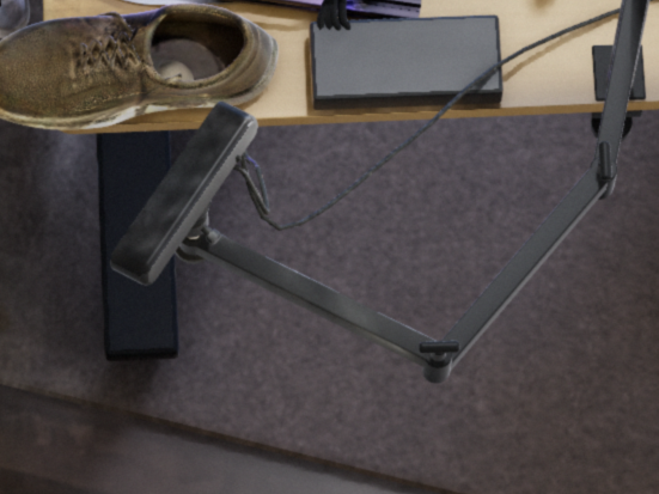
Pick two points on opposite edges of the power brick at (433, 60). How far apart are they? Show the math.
Actual span ≈ 18.1 cm
Edges: (309, 66), (501, 58)
Span in pixels = √((501 − 309)² + (66 − 58)²) = 192 px
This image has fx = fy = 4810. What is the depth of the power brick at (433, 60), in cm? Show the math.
Distance = focal length × actual span ÷ span in pixels = 4810 × 18.1 ÷ 192 = 453.4 cm
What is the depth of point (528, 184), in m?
5.365
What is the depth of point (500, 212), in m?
5.355
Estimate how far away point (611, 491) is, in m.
5.242
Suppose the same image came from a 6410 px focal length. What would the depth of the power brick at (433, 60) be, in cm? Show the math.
Distance = focal length × actual span ÷ span in pixels = 6410 × 18.1 ÷ 192 = 604.3 cm
